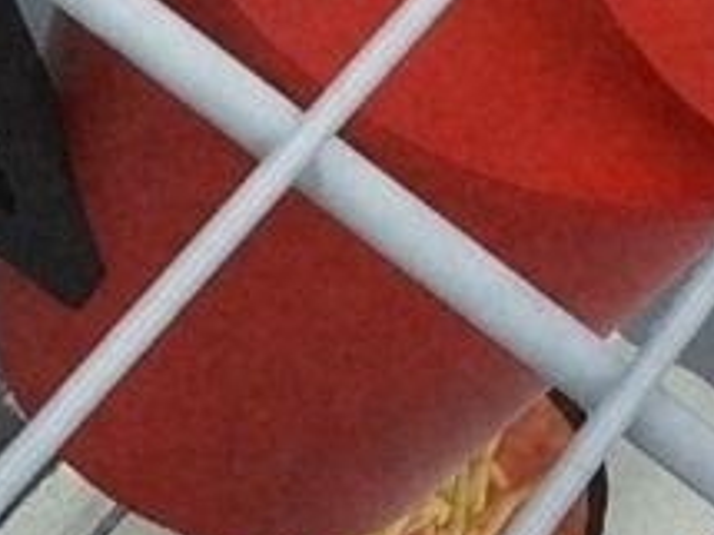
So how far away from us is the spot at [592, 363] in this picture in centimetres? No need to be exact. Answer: Approx. 22 centimeters
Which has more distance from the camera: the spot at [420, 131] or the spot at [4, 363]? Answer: The spot at [4, 363]
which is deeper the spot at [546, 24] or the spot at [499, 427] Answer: The spot at [499, 427]
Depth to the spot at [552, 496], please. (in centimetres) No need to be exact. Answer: Approx. 21 centimeters
